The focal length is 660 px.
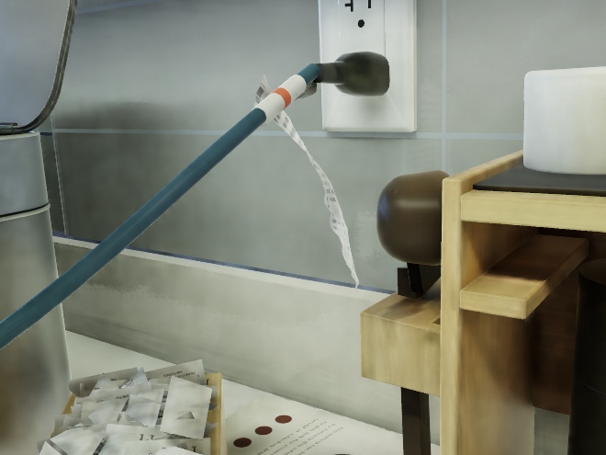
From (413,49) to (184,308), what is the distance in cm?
29.1

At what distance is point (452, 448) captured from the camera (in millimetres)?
277

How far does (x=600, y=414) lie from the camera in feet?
0.894

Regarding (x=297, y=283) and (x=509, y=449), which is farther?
(x=297, y=283)

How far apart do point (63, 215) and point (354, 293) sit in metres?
0.342

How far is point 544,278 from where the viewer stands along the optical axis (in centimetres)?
27.2

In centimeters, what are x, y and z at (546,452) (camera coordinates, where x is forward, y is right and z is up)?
(39.6, 14.4, -13.3)

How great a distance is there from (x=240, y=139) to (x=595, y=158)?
0.154 meters

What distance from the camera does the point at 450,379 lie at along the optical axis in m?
0.272

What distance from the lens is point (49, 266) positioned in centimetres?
42.7

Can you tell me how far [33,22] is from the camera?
0.449m

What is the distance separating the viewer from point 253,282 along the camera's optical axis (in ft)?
1.666

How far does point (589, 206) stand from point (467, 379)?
0.302 feet

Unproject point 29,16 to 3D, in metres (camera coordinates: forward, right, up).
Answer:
(0.452, -0.188, 0.145)

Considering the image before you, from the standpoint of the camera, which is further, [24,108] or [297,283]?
[297,283]

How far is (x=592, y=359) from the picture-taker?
10.75 inches

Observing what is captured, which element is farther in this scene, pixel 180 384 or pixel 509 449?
pixel 180 384

